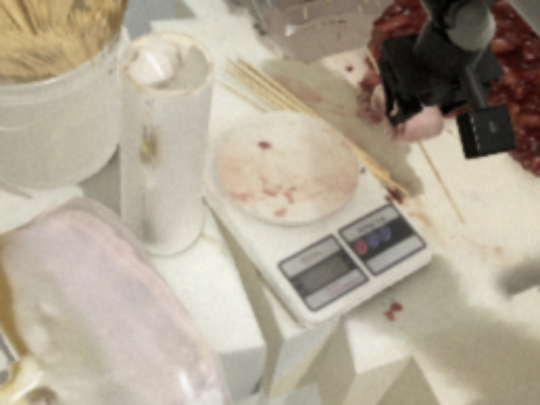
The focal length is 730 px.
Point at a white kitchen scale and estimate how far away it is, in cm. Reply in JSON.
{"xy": [297, 205], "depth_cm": 71.4}
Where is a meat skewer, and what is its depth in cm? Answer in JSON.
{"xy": [418, 134], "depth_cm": 74.8}
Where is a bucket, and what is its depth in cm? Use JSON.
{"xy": [7, 136], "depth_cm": 68.0}
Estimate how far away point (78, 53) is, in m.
0.633
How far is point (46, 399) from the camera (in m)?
0.575
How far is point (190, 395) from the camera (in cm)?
56.7
